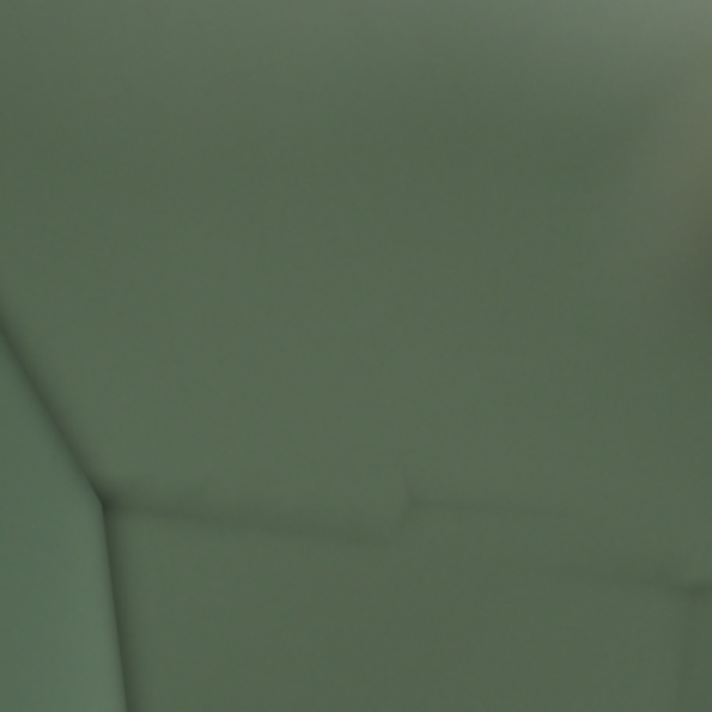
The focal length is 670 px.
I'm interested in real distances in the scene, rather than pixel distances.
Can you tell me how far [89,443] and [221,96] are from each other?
0.202 feet

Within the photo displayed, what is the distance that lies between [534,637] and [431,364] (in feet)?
0.317

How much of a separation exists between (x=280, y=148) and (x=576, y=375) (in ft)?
0.278

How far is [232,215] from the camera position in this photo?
93 mm

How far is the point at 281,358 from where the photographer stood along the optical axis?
0.114 meters

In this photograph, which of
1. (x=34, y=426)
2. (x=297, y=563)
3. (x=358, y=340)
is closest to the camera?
(x=34, y=426)

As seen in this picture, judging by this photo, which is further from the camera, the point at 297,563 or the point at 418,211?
the point at 297,563

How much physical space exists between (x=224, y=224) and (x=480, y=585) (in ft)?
0.386

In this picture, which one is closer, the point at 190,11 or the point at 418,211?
the point at 190,11

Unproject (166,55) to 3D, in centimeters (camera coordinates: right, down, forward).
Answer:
(-2.1, -3.3, 7.5)

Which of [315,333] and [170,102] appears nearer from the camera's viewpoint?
[170,102]

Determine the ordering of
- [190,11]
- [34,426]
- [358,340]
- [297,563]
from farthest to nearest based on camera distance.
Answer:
[297,563] > [358,340] > [34,426] > [190,11]

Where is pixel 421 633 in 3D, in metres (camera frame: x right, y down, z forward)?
(0.016, 0.069, 0.162)

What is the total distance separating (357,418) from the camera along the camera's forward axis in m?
0.131

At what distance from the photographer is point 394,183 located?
10.2 cm

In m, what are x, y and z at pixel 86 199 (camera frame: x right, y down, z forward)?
(-0.033, -0.019, 0.082)

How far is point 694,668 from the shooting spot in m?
0.210

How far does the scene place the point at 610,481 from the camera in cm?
16.8

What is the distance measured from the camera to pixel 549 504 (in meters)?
0.168

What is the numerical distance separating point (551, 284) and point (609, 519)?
0.081 meters

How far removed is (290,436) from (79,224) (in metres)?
0.058

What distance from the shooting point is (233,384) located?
114mm

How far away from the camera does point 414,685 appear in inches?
6.46
